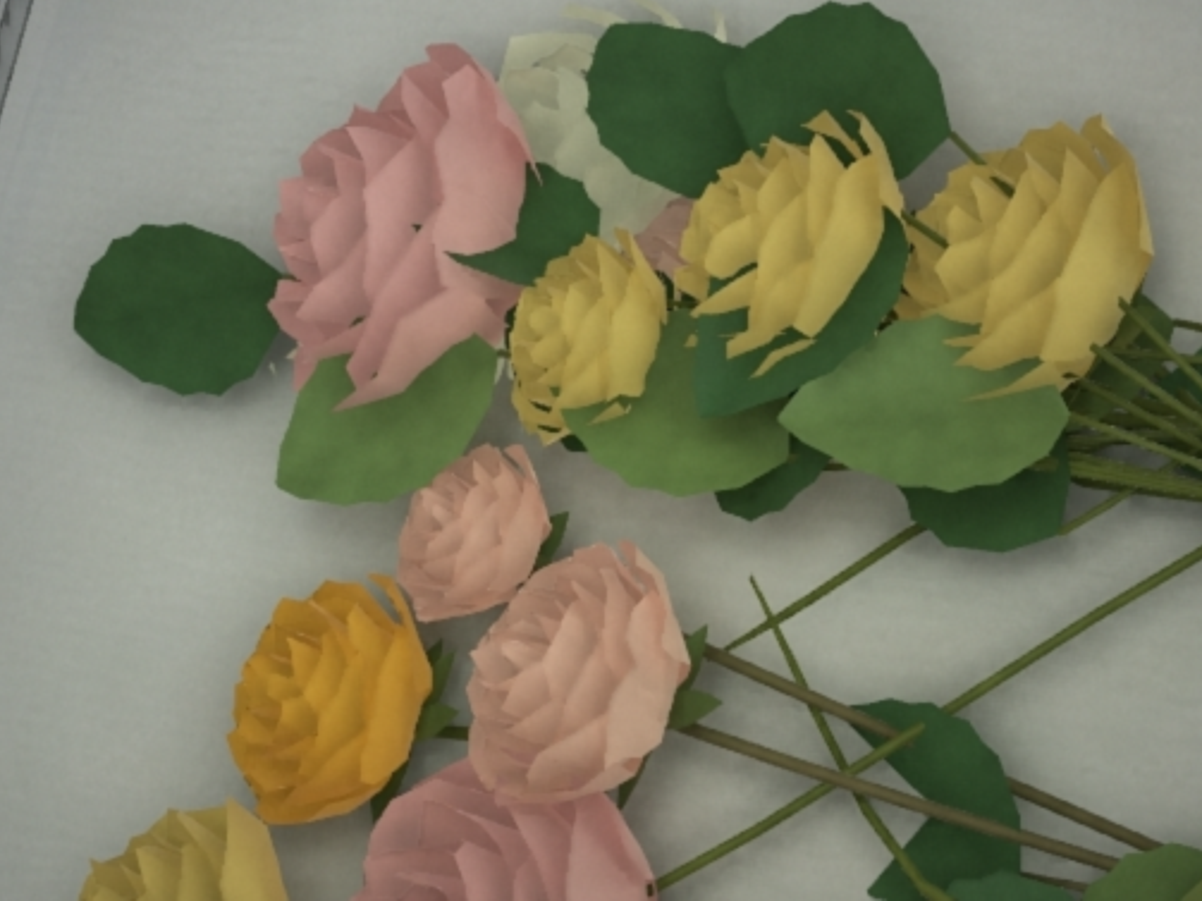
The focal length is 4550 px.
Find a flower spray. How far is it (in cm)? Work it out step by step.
Position in the image: (452, 185)
Opposite edges: (277, 285), (532, 161)
Span in the image = √((532 − 277)² + (285 − 161)²) = 284 px
Real span ≈ 6.4 cm
Distance from the camera = focal length × real span / span in the image = 4550 × 6.4 / 284 = 102.5 cm
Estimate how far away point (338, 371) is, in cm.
100.2
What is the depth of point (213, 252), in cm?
102.8
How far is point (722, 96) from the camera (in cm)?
99.8
